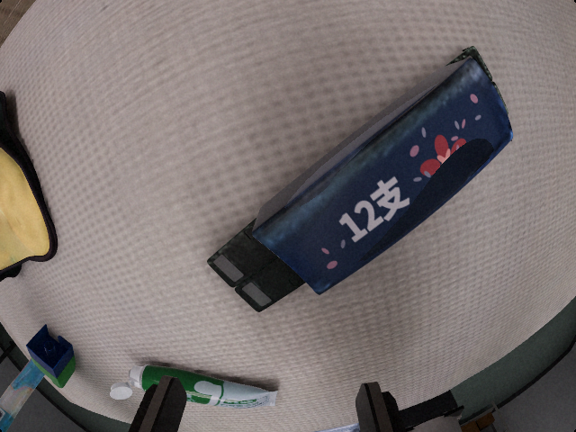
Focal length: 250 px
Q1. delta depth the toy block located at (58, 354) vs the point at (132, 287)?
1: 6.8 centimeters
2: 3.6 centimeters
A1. 2

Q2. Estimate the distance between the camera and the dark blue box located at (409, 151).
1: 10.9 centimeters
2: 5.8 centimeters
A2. 1

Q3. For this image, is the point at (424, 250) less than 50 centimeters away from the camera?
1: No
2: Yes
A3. 2

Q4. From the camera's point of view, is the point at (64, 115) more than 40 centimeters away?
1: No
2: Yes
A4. 1

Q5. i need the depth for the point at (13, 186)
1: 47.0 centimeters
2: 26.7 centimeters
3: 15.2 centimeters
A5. 3

